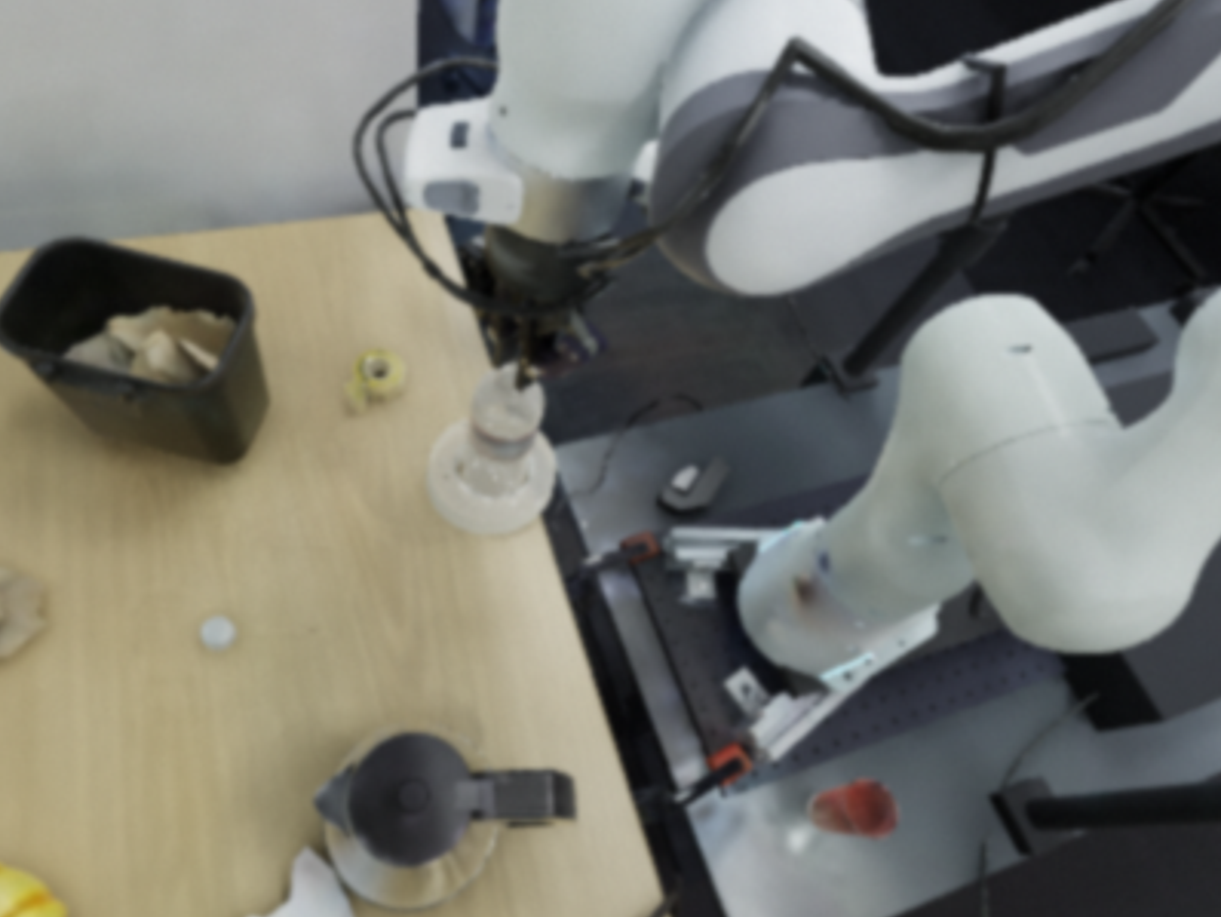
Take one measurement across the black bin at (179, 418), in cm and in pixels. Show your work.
Physical size ≈ 18.2 cm
Edges: (109, 437), (157, 254)
Apparent size = √((157 − 109)² + (437 − 254)²) = 189 px
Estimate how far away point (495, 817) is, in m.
0.46
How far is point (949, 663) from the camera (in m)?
0.84
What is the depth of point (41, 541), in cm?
67.9
